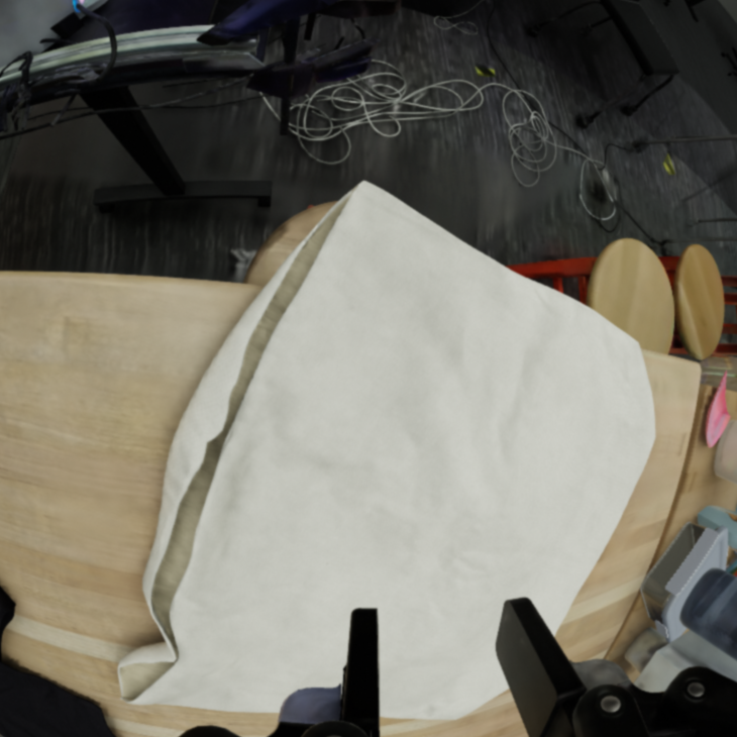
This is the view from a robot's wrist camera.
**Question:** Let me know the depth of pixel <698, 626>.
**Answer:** 24.6cm

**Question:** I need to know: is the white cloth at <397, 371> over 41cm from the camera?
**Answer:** no

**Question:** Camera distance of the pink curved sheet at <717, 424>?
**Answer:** 32.4cm

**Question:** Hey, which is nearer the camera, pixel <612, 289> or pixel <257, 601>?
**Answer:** pixel <257, 601>

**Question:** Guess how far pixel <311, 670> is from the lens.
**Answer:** 21.1cm

